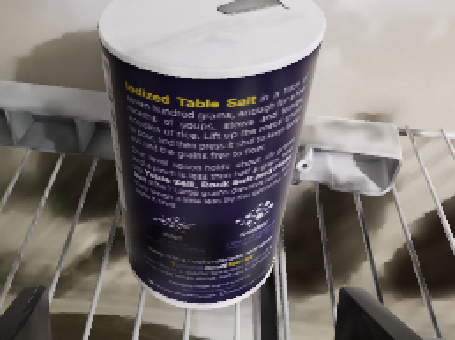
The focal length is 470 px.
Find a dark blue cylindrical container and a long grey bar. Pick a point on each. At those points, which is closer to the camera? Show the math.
Dark blue cylindrical container: pixel (182, 192), depth ≈ 18.9 cm
Long grey bar: pixel (62, 131), depth ≈ 35.7 cm
Comparison: 18.9 < 35.7
Answer: dark blue cylindrical container
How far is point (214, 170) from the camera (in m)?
0.179
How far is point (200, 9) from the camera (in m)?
0.184
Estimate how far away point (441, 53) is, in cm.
34.7
